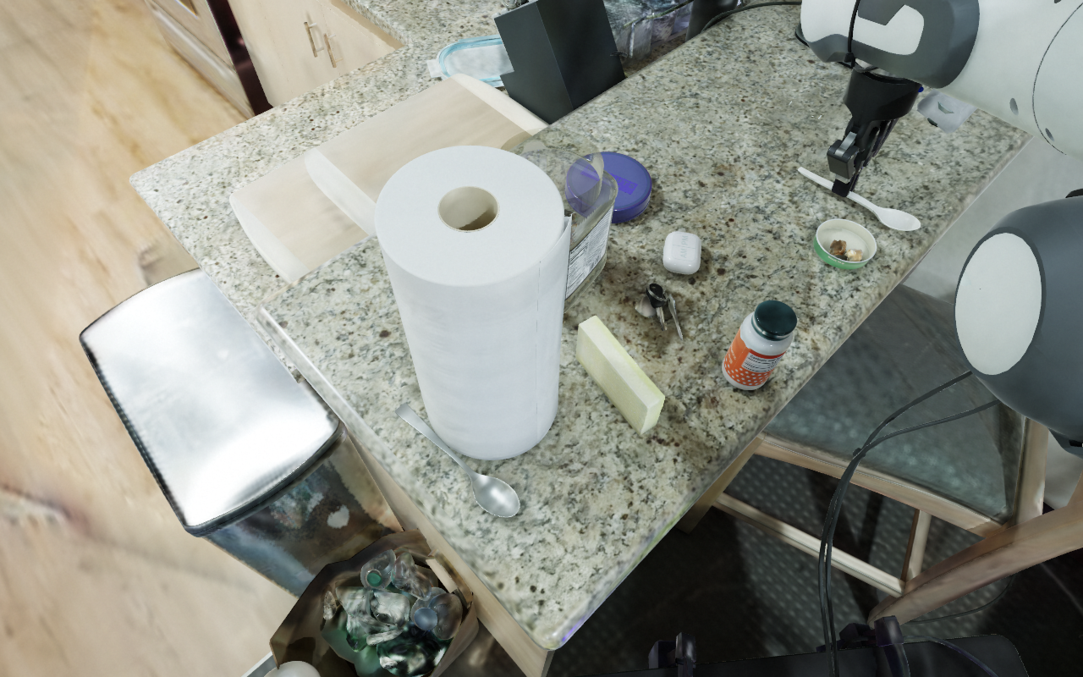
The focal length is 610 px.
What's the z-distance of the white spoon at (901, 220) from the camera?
31.1 inches

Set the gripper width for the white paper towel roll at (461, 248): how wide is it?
5.0 inches

